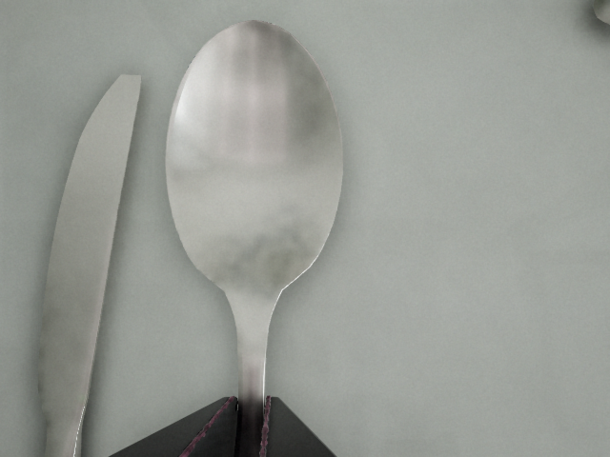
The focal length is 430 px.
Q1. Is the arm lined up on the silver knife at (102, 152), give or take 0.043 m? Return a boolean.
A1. false

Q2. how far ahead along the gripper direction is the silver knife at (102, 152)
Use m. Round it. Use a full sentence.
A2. For the fingertips to be even with the silver knife at (102, 152), the arm must advance 0.06 m.

